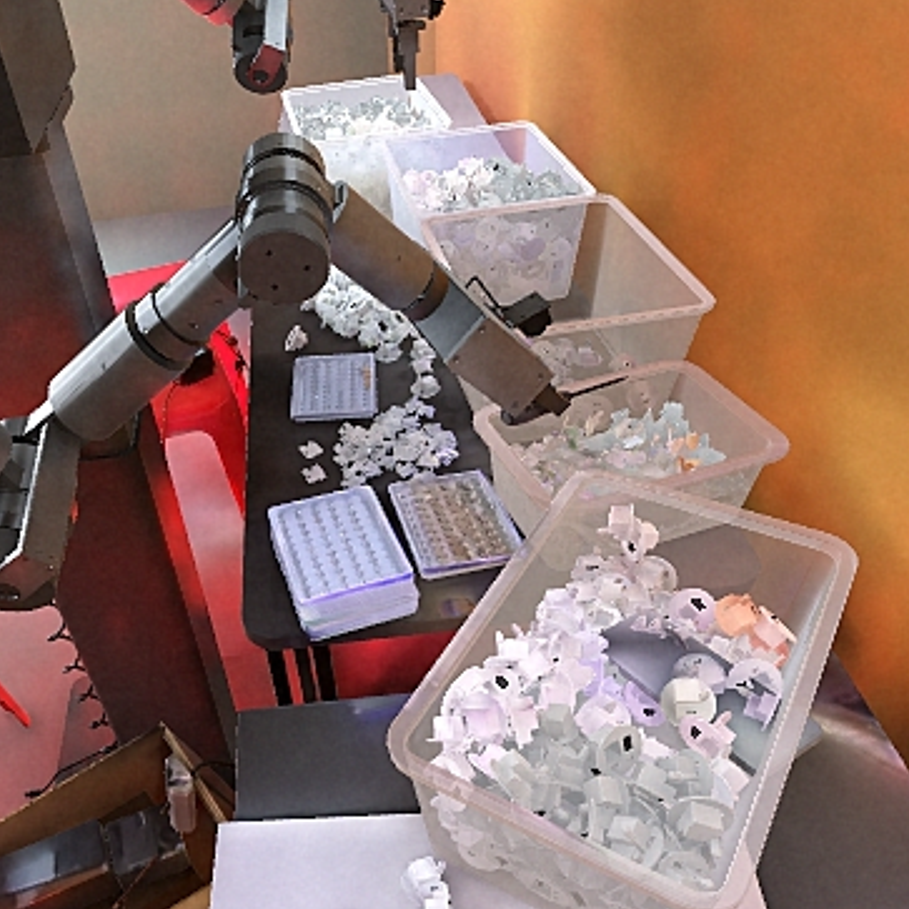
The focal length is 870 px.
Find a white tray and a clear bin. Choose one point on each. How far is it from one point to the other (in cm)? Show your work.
White tray: pixel (364, 559), depth: about 73.2 cm
Clear bin: pixel (559, 722), depth: about 51.0 cm
Gap across the image: about 14.8 cm
Depth gap = 73.2 - 51.0 = 22.2 cm
Straight-line distance = sqrt(gap across the image^2 + depth gap^2) = sqrt(14.8^2 + 22.2^2) = 26.7 cm
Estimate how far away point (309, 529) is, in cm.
76.6
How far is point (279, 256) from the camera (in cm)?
51.4
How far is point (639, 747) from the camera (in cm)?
50.2
